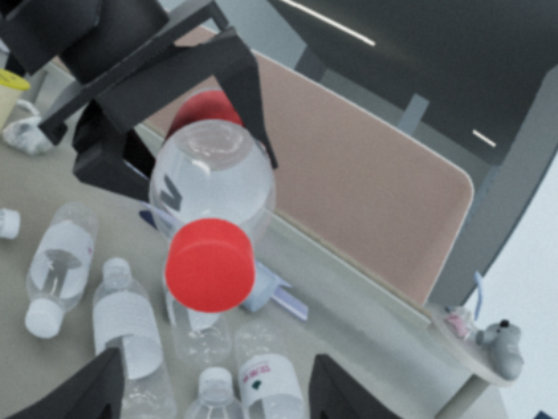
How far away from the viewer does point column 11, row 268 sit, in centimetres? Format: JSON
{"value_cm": 37.3}
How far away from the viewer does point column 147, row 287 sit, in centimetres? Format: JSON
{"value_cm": 50.5}
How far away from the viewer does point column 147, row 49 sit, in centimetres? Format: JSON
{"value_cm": 16.5}
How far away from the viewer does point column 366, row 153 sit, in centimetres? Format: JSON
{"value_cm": 58.9}
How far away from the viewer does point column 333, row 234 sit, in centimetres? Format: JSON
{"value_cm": 61.2}
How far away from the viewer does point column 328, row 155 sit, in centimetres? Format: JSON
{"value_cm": 60.5}
